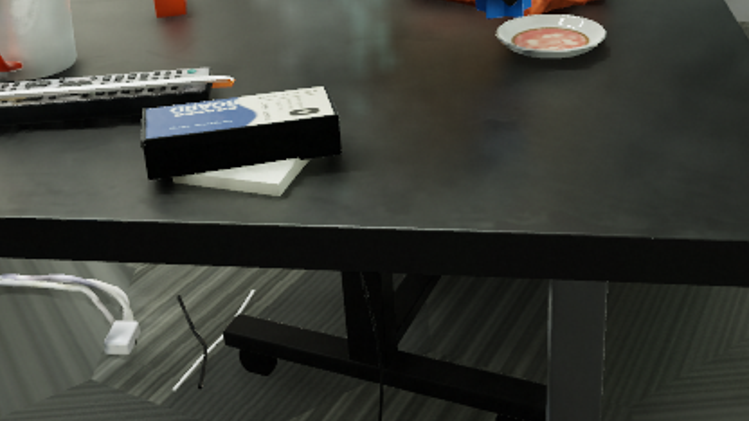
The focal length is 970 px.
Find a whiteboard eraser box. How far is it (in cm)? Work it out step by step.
Pixel: (270, 117)
Opposite edges: (140, 145), (339, 120)
Apparent span = sqrt((339 - 140)^2 + (145 - 120)^2) = 201 px
Actual span: about 12.8 cm
Depth = focal length * actual span / apparent span = 970 * 12.8 / 201 = 61.8 cm
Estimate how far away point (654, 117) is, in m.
0.67
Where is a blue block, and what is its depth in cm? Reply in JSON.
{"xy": [496, 4], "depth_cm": 75.9}
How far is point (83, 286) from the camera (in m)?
2.02
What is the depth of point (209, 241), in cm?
59.1
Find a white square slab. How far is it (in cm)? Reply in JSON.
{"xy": [276, 180], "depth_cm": 60.7}
